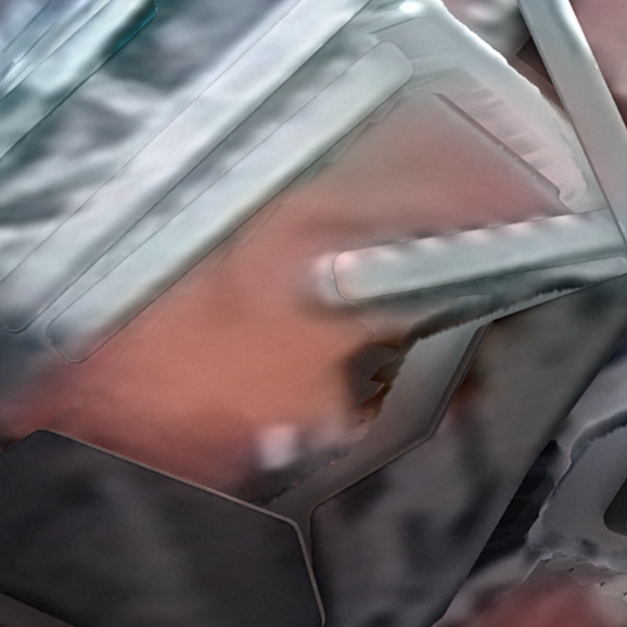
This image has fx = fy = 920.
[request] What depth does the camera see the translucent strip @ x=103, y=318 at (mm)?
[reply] That's 190 millimeters.
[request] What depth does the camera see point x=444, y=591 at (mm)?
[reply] I'd say 179 millimeters.
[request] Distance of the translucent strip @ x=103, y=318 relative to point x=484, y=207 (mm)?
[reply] It's about 86 millimeters.
